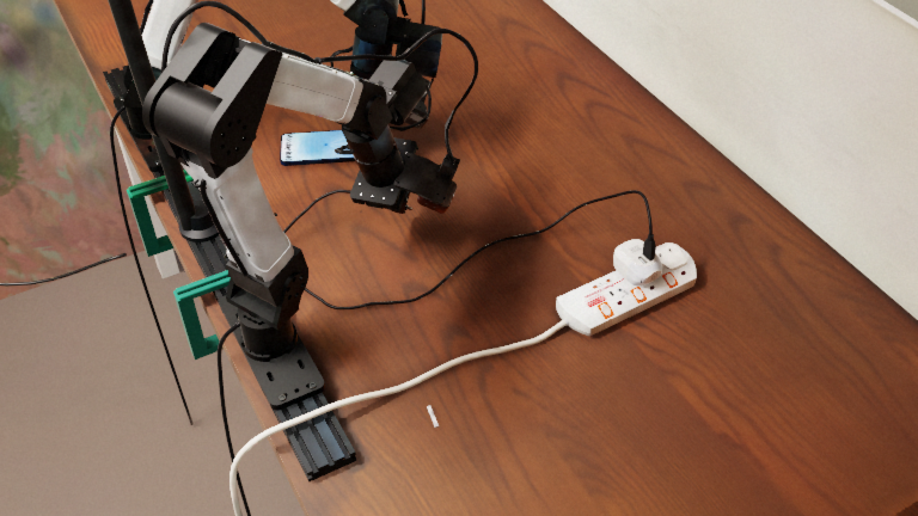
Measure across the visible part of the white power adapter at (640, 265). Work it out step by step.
Actual size ≈ 6.7 cm
Opposite edges: (619, 244), (654, 280)
Apparent size = √((654 − 619)² + (280 − 244)²) = 50 px
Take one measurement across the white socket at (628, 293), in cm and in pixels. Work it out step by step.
Actual size ≈ 6.3 cm
Opposite edges: (618, 272), (637, 312)
Apparent size = √((637 − 618)² + (312 − 272)²) = 44 px
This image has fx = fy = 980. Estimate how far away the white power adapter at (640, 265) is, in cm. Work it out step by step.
Distance from the camera = focal length × actual size / apparent size = 980 × 6.7 / 50 = 131.3 cm
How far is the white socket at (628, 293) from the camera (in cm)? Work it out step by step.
Distance from the camera = focal length × actual size / apparent size = 980 × 6.3 / 44 = 140.3 cm
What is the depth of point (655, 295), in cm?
130.6
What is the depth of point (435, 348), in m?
1.267
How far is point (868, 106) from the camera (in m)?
1.258
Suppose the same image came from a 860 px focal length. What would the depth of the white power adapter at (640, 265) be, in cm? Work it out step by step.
Distance from the camera = focal length × actual size / apparent size = 860 × 6.7 / 50 = 115.2 cm
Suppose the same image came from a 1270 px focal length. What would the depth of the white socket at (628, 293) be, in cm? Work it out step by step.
Distance from the camera = focal length × actual size / apparent size = 1270 × 6.3 / 44 = 181.8 cm
